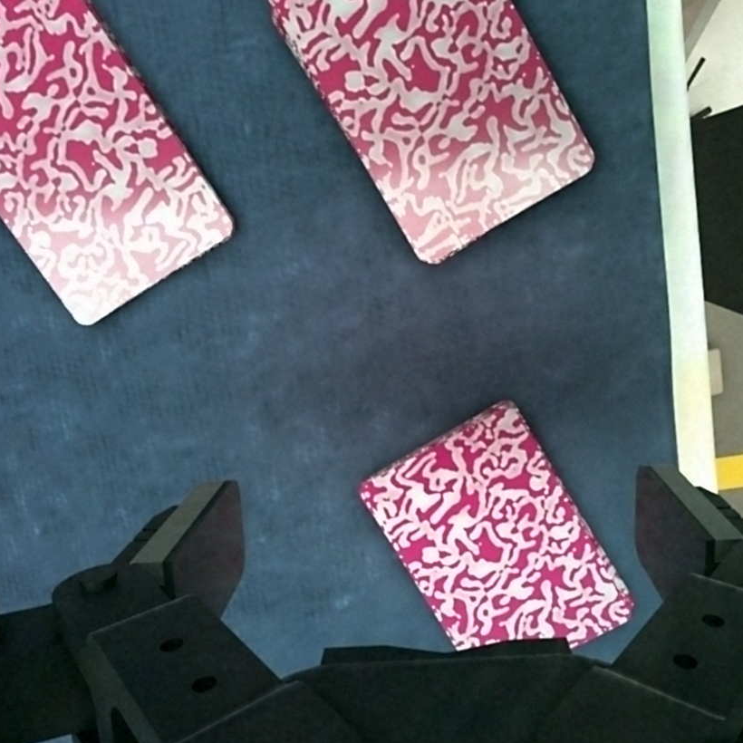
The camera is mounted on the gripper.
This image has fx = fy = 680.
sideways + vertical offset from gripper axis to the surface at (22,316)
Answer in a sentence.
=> The alignment correction needed for the surface at (22,316) in the gripper's frame is 130 mm left and 32 mm up.
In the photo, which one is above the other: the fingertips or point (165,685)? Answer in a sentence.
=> In the photo, the fingertips are above point (165,685).
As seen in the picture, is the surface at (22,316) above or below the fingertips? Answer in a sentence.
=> The surface at (22,316) appears above the fingertips in the picture.
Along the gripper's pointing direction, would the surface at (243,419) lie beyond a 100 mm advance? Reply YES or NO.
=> NO
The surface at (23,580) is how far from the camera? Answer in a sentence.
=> The camera is separated from the surface at (23,580) by 230 mm.
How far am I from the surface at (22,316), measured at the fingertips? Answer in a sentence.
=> The surface at (22,316) lies roughly 152 mm from the fingertips.
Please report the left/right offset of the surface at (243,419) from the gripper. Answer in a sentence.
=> The left-right offset of the surface at (243,419) with respect to the end effector is 63 mm left.
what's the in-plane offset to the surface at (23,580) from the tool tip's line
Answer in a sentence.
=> To point right at the surface at (23,580), I need to shift 141 mm left and 58 mm down.
